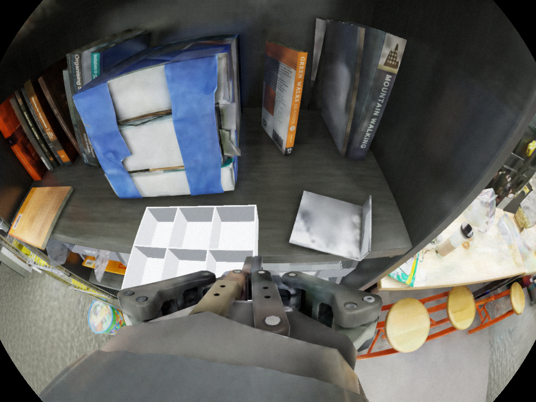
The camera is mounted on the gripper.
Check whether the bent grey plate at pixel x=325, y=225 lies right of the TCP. yes
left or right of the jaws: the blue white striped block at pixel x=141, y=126 left
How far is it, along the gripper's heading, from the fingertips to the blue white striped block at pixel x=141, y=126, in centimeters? 4.1
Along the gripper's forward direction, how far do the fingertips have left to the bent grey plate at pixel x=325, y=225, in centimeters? 9.3
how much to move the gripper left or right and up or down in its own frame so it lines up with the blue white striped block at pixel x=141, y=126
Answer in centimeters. 13.6 to the left and 14.0 up
